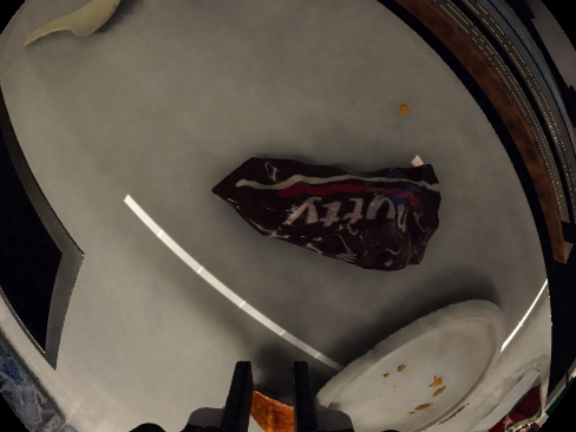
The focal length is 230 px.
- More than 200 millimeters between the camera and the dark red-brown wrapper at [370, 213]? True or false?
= False.
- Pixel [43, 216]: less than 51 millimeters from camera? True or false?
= False.
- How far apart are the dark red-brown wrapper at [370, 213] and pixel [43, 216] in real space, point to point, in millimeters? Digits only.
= 178
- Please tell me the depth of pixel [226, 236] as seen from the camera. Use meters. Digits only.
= 0.091
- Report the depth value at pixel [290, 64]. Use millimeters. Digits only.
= 80
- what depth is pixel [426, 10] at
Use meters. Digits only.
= 0.119
